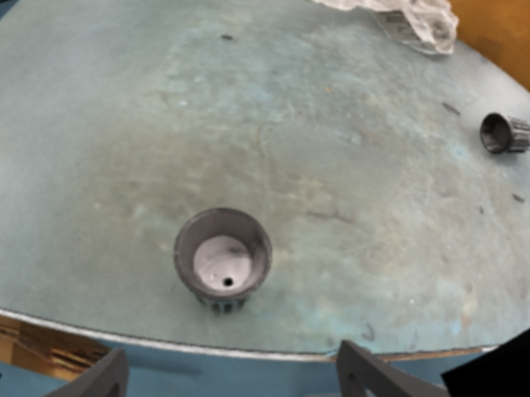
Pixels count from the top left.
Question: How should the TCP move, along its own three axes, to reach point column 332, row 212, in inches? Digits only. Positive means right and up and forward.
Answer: (+3.4, +0.6, +5.6)

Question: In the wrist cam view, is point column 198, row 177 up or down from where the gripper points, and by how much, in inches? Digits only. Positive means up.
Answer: +1.4

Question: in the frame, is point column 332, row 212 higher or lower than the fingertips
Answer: higher

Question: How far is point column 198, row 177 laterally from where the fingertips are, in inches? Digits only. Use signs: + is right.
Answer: -0.9

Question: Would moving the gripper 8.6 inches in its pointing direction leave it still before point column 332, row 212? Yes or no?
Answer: no

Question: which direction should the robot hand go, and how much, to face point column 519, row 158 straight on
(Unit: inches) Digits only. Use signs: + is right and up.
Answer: (+15.4, +3.1)

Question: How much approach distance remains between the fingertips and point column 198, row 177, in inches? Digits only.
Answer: 6.5

